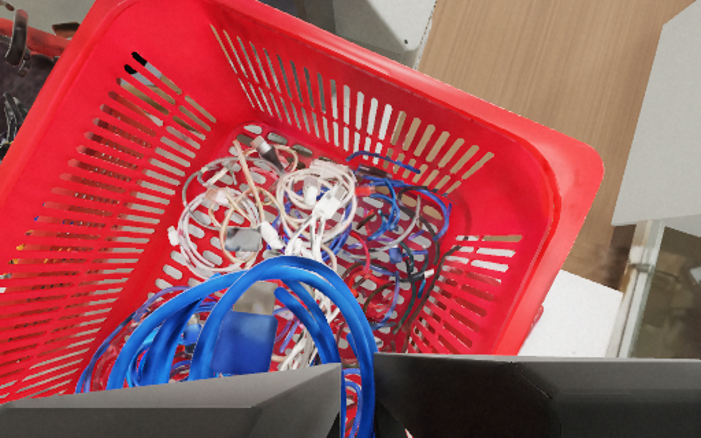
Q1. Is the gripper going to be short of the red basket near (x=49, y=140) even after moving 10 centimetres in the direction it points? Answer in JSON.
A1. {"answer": false}

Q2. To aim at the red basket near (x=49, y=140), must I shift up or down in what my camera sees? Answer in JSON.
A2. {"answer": "up"}

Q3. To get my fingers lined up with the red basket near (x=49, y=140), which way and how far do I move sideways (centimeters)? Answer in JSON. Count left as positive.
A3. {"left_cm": 16.7}

